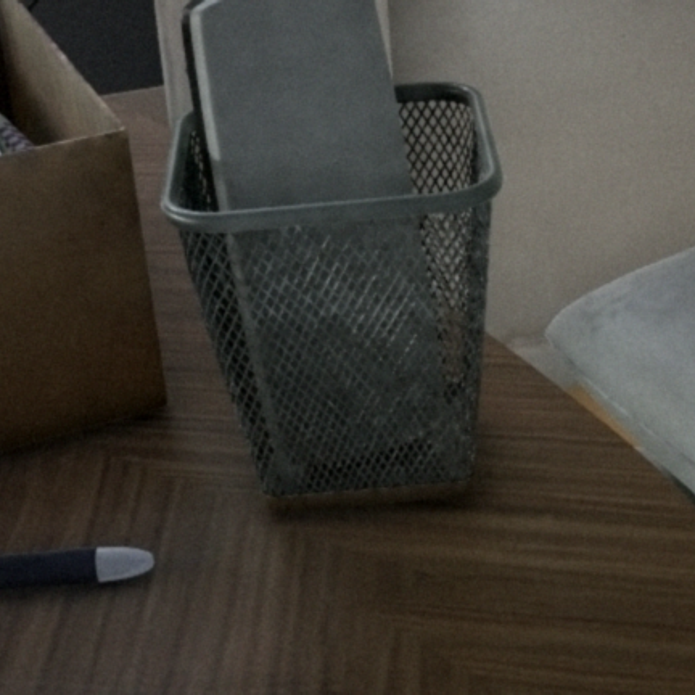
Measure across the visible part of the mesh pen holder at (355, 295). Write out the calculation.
Physical size ≈ 9.0 cm
Opposite edges: (201, 309), (487, 285)
Apparent size = √((487 − 201)² + (309 − 285)²) = 287 px
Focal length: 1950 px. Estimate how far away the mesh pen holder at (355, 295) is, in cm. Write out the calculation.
Distance = focal length × physical size / apparent size = 1950 × 9.0 / 287 = 61.1 cm
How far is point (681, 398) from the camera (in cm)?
115.4
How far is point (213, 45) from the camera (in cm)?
58.8
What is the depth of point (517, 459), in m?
0.637
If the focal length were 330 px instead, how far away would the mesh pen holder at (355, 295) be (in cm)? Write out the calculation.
Distance = focal length × physical size / apparent size = 330 × 9.0 / 287 = 10.3 cm
